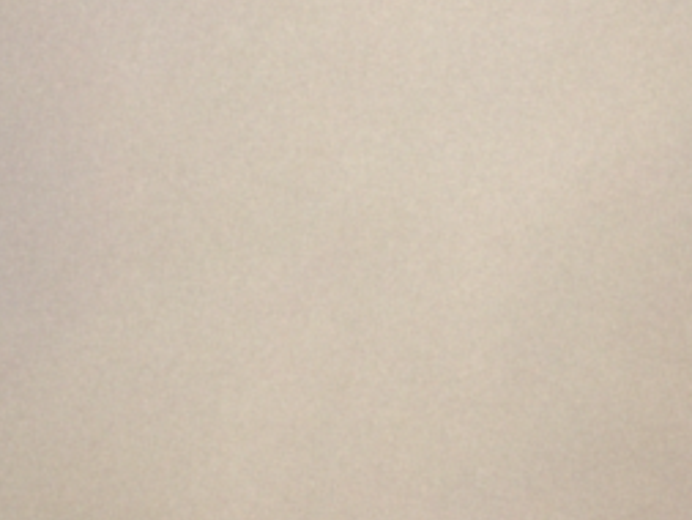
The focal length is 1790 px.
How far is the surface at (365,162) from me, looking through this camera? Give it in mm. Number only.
171
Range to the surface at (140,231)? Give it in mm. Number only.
170
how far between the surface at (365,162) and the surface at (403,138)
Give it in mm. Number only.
4
